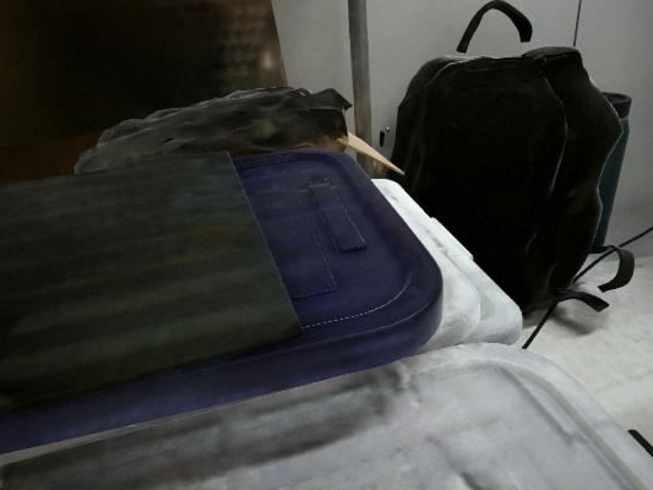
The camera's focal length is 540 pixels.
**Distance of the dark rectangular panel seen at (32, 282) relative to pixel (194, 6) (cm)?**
50.2 centimeters

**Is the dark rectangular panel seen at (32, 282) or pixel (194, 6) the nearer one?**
The dark rectangular panel seen at (32, 282)

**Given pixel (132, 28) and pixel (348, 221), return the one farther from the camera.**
Pixel (132, 28)

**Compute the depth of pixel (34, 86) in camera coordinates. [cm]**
68.3 centimeters

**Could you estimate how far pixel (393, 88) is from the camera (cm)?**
87.0 centimeters

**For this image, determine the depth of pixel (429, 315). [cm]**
27.8 centimeters

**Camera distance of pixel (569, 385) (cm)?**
30.1 centimeters

